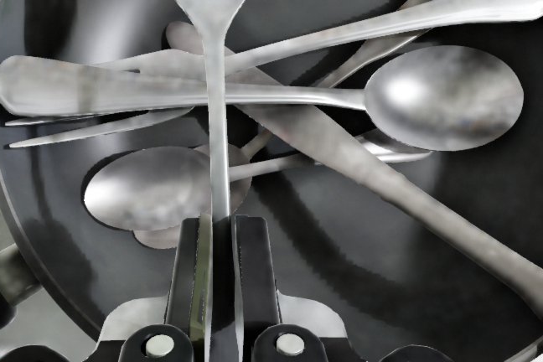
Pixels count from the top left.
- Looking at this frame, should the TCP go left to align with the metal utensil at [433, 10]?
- No
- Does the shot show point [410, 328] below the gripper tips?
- Yes.
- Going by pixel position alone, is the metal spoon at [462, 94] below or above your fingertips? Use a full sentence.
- The metal spoon at [462, 94] appears above the fingertips in the picture.
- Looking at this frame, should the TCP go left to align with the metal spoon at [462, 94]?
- No
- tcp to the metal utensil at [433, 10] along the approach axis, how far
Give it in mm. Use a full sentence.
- Measured along the approach axis, the fingertips are short of the metal utensil at [433, 10] by 72 mm.
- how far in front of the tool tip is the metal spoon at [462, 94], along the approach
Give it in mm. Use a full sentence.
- The remaining forward travel before the fingers are even with the metal spoon at [462, 94] is 83 mm.
